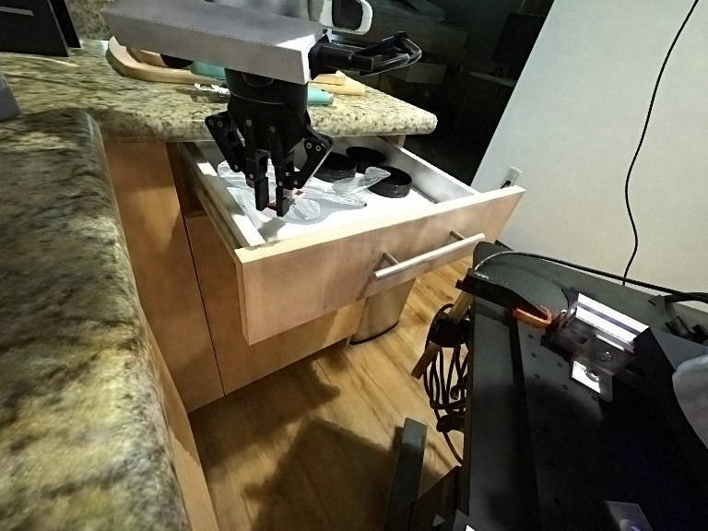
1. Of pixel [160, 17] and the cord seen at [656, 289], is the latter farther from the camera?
yes
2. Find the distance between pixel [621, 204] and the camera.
1.291 m
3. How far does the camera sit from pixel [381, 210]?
0.518 m
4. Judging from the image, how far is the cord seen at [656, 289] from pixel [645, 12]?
1.425 m
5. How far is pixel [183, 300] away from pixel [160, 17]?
0.485 m
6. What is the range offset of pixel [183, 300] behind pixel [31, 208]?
0.381 m
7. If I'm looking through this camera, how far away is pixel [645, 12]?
1.095 m
